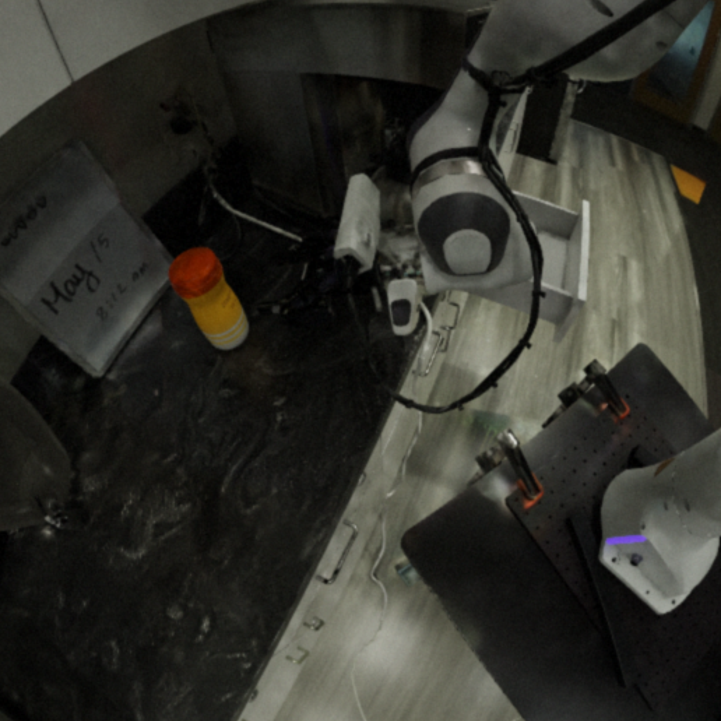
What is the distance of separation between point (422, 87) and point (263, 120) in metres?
0.293

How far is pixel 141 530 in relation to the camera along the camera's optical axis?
0.456 metres

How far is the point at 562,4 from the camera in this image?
0.407 ft

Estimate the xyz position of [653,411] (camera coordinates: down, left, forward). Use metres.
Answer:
(0.080, -0.514, 0.536)

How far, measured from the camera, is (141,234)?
0.619m

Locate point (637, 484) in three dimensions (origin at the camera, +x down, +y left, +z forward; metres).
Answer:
(0.147, -0.347, 0.376)

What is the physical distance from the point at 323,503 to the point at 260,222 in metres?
0.532

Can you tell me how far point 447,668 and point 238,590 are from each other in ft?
3.285

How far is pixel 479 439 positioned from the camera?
1.374 metres

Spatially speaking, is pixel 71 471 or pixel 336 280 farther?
pixel 71 471

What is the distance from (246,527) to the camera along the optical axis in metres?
0.458

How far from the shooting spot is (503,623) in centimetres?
40.0

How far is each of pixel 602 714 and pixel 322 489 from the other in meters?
0.548

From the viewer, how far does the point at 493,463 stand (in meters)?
0.550

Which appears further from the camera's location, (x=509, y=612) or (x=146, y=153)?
(x=146, y=153)

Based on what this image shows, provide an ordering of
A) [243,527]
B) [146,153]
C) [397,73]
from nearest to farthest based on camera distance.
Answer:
[397,73] → [243,527] → [146,153]

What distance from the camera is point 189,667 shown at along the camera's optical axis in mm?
355
